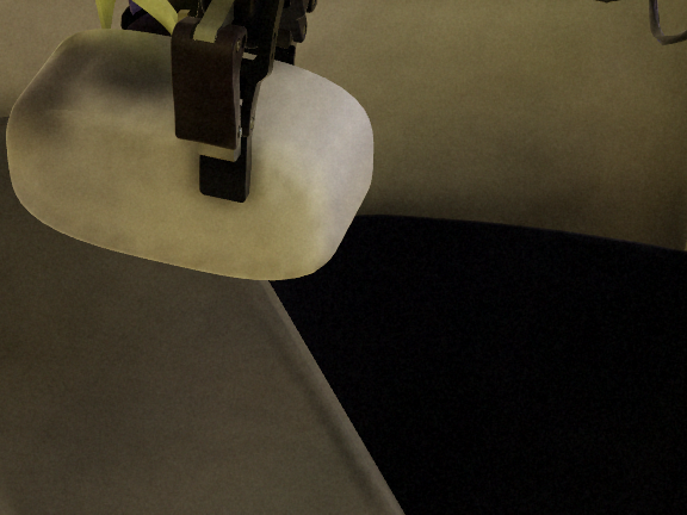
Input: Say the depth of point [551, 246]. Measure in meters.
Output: I'd say 1.63 m.
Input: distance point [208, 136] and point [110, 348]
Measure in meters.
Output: I'd say 0.32 m.
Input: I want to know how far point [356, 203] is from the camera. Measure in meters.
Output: It's roughly 1.12 m from the lens.
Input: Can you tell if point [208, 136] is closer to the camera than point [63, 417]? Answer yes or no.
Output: Yes
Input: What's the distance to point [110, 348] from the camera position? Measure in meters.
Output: I'd estimate 1.32 m.
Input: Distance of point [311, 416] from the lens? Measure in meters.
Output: Roughly 1.29 m.
